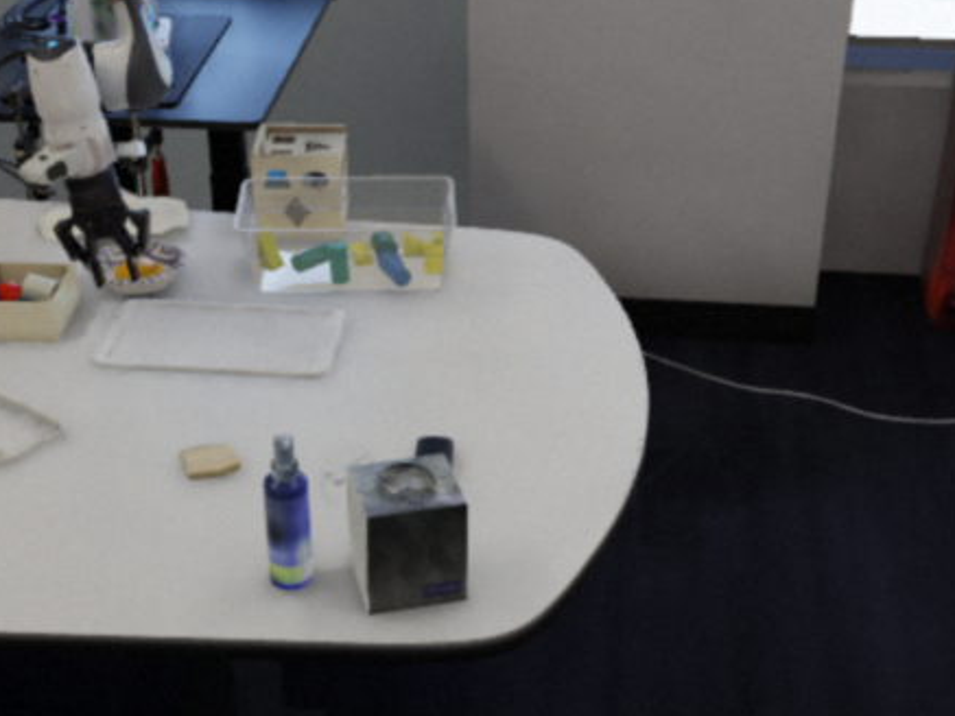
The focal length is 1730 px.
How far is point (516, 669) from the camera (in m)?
3.02
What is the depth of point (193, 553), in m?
2.04
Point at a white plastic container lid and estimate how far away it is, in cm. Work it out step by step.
Location: (291, 328)
Edges: (104, 332), (340, 344)
Span in the image = √((340 − 104)² + (344 − 332)²) = 236 px
Real span ≈ 34.3 cm
Distance from the camera = focal length × real span ÷ span in the image = 1730 × 34.3 ÷ 236 = 251.4 cm
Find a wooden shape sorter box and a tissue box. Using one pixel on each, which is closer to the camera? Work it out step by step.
Wooden shape sorter box: pixel (298, 151), depth ≈ 277.5 cm
Tissue box: pixel (416, 570), depth ≈ 192.3 cm
Comparison: 192.3 < 277.5
Closer: tissue box
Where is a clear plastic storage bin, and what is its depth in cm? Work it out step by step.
Location: (387, 254)
Edges: (240, 234), (450, 234)
Span in the image = 450 − 240 = 210 px
Real span ≈ 30.9 cm
Distance from the camera = focal length × real span ÷ span in the image = 1730 × 30.9 ÷ 210 = 254.6 cm
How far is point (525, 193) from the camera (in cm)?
394.2
